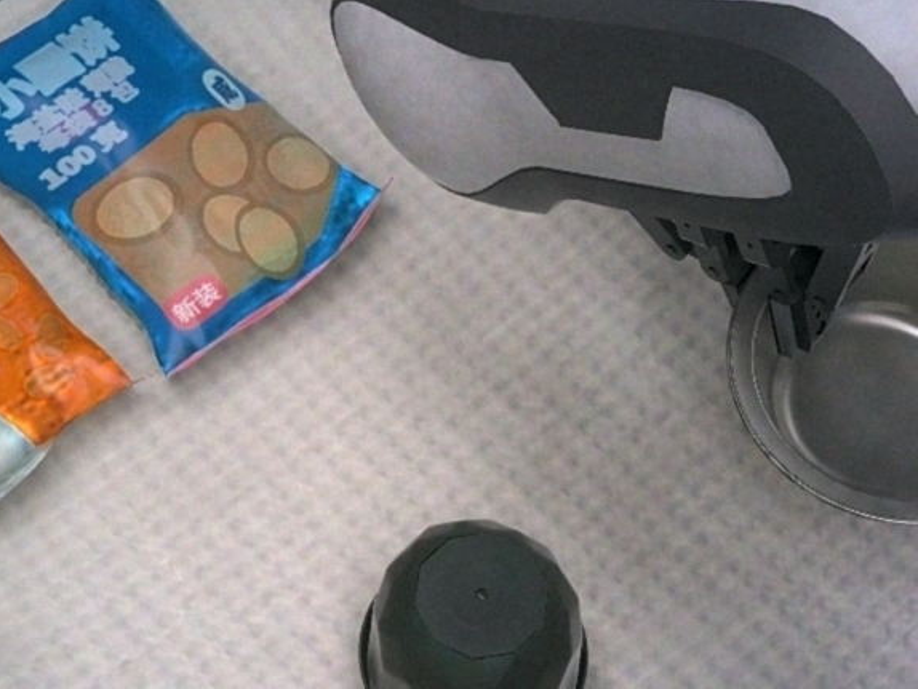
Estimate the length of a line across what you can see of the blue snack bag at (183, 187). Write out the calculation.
Real size: about 15.4 cm
Endpoints: (17, 33), (295, 291)
Apparent size = sqrt((295 - 17)^2 + (291 - 33)^2) = 379 px
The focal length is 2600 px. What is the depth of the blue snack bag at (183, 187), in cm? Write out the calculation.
Depth = focal length * real size / apparent size = 2600 * 15.4 / 379 = 105.6 cm
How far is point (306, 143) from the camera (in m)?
1.034
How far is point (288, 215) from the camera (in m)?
1.012
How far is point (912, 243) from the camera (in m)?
0.977
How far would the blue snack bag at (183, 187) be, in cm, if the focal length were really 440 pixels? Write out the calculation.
Depth = focal length * real size / apparent size = 440 * 15.4 / 379 = 17.9 cm
